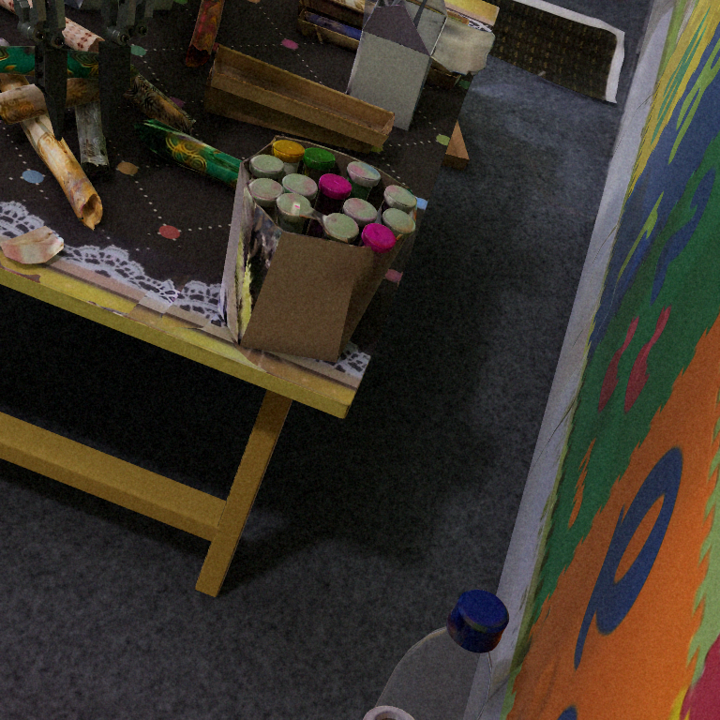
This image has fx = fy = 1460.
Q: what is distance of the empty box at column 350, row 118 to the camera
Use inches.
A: The camera is 42.7 inches from the empty box at column 350, row 118.
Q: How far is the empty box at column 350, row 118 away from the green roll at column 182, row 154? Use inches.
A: ~5.6 inches
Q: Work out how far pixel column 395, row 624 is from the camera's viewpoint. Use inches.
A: Looks like 43.7 inches.
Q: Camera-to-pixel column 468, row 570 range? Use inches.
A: 46.2 inches, roughly.
